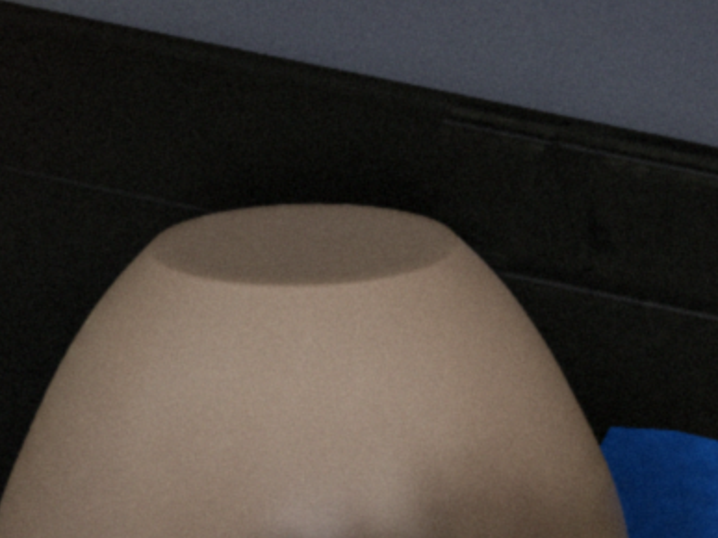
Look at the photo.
z offset the point at (269, 73) from the point at (208, 505): 6.0in
z offset the point at (410, 199) from the point at (351, 496): 5.1in
z offset the point at (483, 60) from the point at (687, 273): 1.7in
real distance the point at (269, 73) to the point at (208, 505): 6.5in
camera-to-point at (353, 199) distance: 9.7in
